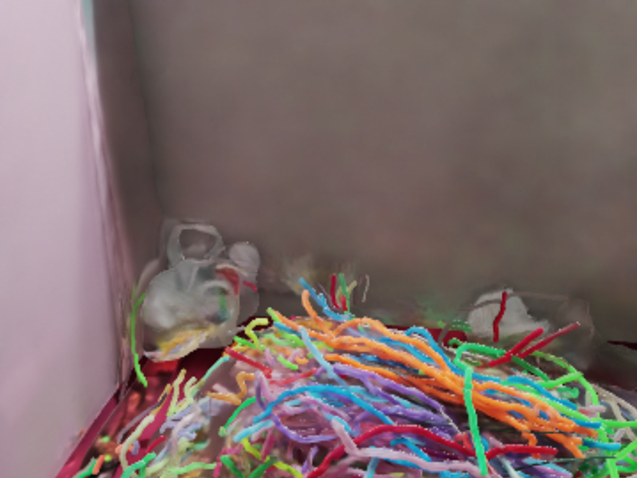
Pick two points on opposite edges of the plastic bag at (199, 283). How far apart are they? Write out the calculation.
Physical size ≈ 15.5 cm
Opposite edges: (199, 225), (199, 348)
Size in the image = 348 − 225 = 123 px
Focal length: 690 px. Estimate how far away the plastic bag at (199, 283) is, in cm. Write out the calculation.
Depth = focal length × physical size / size in the image = 690 × 15.5 / 123 = 87.0 cm
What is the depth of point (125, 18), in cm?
79.9
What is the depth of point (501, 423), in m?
0.573
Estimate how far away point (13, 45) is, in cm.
61.6
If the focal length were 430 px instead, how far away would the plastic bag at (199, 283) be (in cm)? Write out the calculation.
Depth = focal length × physical size / size in the image = 430 × 15.5 / 123 = 54.2 cm
